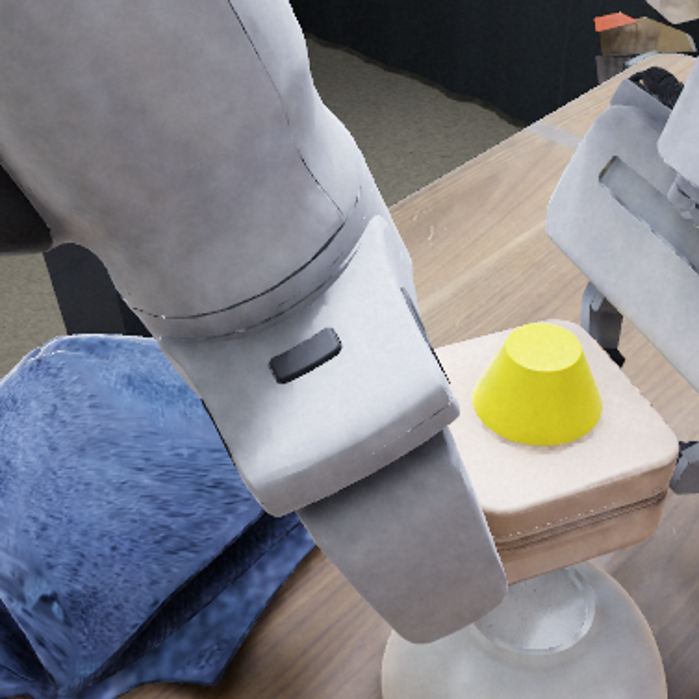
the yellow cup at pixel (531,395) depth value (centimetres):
39.8
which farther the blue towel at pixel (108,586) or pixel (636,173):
blue towel at pixel (108,586)
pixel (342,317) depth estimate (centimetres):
29.2
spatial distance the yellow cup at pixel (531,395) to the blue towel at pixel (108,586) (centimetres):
25.6
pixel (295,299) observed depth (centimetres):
29.5
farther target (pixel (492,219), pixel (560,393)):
pixel (492,219)
